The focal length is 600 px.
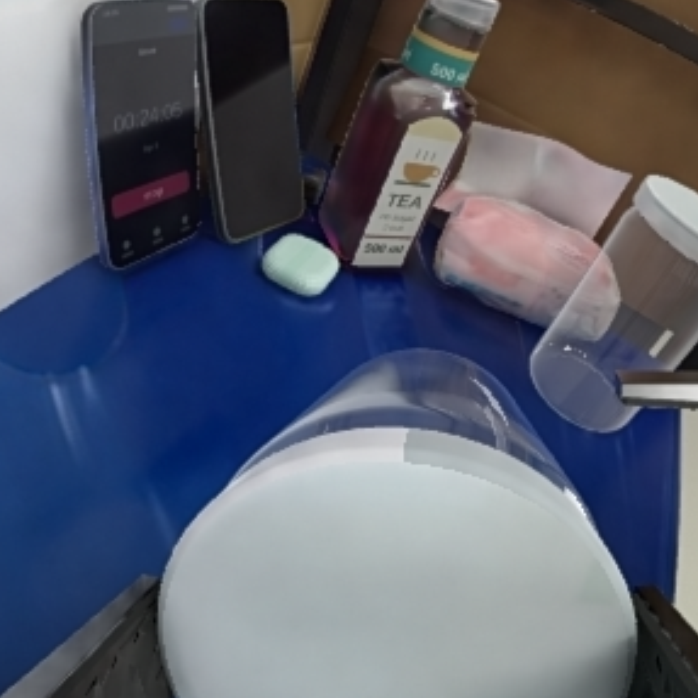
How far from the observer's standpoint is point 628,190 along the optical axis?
0.455 m

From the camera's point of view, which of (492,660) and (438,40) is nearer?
(492,660)

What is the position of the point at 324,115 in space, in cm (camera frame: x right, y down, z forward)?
(-2.5, -20.6, 50.4)

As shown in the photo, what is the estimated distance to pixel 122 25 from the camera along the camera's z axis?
0.266m

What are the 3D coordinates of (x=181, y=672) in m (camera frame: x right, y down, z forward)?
(-0.031, 0.057, 0.093)

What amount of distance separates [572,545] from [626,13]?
40.3 cm

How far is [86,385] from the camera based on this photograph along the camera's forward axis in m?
0.274

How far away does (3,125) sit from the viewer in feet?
0.835

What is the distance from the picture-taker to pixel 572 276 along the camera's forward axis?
0.411m

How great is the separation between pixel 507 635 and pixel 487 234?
36.0 cm

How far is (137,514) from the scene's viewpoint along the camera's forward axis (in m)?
0.238

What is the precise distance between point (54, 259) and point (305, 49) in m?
0.266

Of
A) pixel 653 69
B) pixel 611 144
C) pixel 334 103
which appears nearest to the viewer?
pixel 653 69

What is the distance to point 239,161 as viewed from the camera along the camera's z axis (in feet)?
1.206

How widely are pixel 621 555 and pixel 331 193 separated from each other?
0.986 feet

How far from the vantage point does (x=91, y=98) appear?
27.1cm

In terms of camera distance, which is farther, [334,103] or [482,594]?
[334,103]
